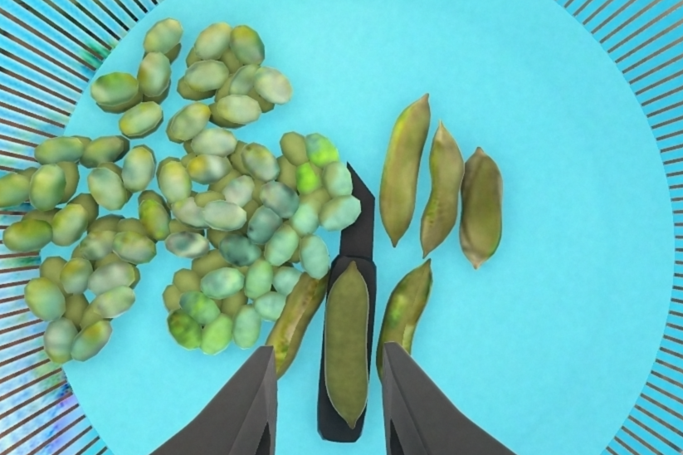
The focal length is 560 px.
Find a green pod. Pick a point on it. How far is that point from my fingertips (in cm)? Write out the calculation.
Where the fingertips would meet: pixel (329, 367), depth ≈ 11.5 cm
Green pod: pixel (401, 212), depth ≈ 17.6 cm
Ahead = object depth − fingertip depth = 17.6 − 11.5 = 6.1 cm
Right of the fingertips ≈ 2.2 cm
Down from the fingertips ≈ -3.1 cm
Total distance = √(ahead² + right² + down²) = √(6.1² + 2.2² + (-3.1)²) = 7.2 cm
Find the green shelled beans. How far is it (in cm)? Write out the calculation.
Pixel: (241, 82)
Edges: (99, 137), (270, 322)
Apparent size = √((270 − 99)² + (322 − 137)²) = 252 px
Physical size ≈ 7.8 cm
Depth = focal length × physical size / apparent size = 560 × 7.8 / 252 = 17.3 cm
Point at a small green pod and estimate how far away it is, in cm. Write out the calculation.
Pixel: (480, 196)
Edges: (479, 266), (482, 149)
Apparent size = √((482 − 479)² + (266 − 149)²) = 117 px
Physical size ≈ 3.7 cm
Depth = focal length × physical size / apparent size = 560 × 3.7 / 117 = 17.7 cm
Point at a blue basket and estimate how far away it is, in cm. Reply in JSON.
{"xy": [358, 61], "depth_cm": 18.6}
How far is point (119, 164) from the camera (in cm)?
18.4
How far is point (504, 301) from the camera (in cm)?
18.7
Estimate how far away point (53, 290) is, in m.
0.168
